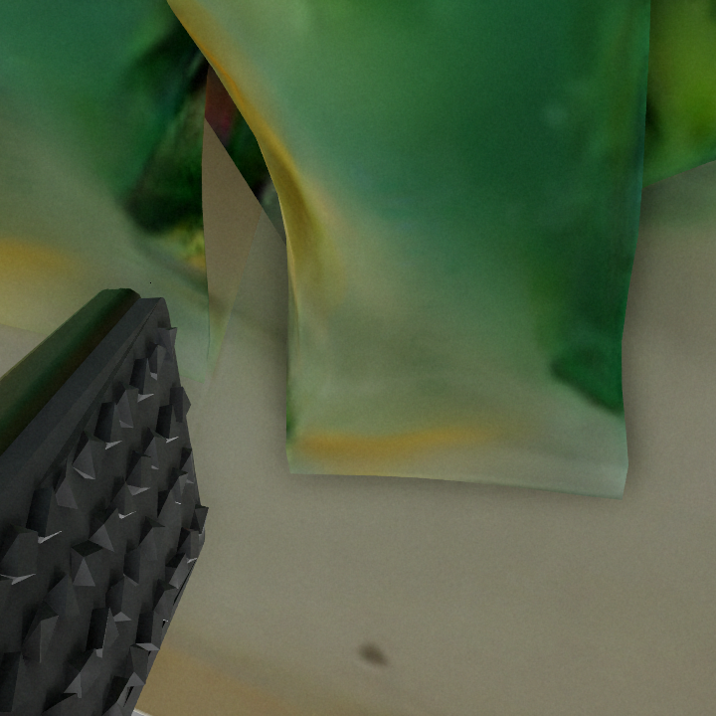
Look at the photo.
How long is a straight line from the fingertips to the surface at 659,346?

3.0 centimeters

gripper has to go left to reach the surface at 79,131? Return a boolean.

True

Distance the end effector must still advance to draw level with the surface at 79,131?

1.7 centimeters

